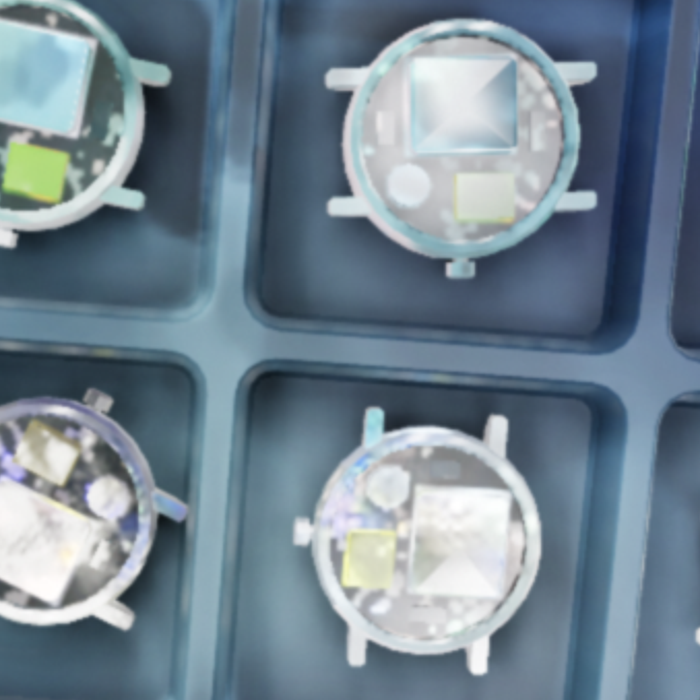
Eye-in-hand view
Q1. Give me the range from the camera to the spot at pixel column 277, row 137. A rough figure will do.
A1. 28 cm

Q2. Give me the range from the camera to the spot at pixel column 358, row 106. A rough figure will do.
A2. 27 cm

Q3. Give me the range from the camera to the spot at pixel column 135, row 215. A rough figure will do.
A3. 28 cm

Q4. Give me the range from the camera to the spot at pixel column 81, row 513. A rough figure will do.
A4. 27 cm

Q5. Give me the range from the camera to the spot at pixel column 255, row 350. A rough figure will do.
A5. 27 cm

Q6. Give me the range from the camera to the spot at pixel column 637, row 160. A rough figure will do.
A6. 28 cm

